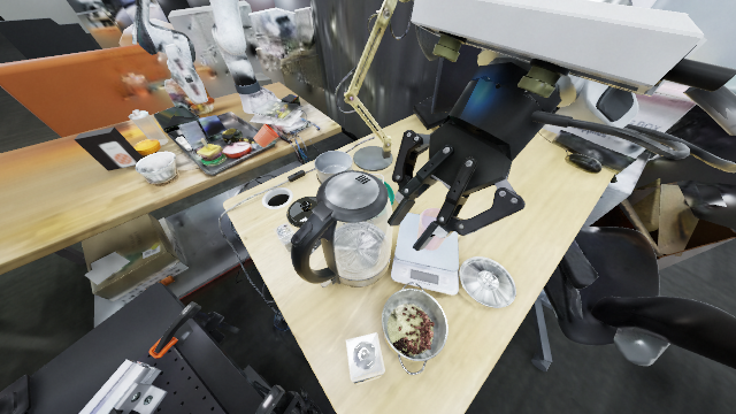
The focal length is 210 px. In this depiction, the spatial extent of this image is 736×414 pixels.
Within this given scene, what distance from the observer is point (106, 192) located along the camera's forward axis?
806mm

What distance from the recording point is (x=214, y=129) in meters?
1.056

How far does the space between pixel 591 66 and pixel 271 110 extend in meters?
1.264

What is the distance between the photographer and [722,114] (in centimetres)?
8.6

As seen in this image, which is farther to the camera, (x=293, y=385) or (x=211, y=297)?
(x=211, y=297)

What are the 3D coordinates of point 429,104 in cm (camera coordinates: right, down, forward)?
(30.4, -50.9, 105.7)

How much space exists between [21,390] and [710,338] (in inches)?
49.51

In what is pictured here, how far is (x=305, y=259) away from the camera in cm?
34.0

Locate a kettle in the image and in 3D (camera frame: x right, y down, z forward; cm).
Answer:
[343,224], at (-3.9, 2.8, 34.0)

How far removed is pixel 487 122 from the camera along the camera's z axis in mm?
167

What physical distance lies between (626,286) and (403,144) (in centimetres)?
113.1

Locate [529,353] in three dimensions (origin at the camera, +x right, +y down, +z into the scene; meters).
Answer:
(0.800, 0.726, 1.058)

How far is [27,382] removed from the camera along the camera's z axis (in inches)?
15.49

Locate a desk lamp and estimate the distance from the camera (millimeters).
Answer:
[374,162], 776 millimeters

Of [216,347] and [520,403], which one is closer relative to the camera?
[216,347]

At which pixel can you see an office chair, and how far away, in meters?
(602, 309), 0.649 meters

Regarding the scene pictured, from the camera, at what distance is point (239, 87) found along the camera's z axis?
1.130m

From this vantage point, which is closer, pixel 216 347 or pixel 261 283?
pixel 216 347

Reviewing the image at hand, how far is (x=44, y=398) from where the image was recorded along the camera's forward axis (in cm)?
38.8

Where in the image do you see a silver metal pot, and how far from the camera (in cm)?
(401,297), 45.6 cm

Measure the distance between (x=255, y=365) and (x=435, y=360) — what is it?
1.032 metres
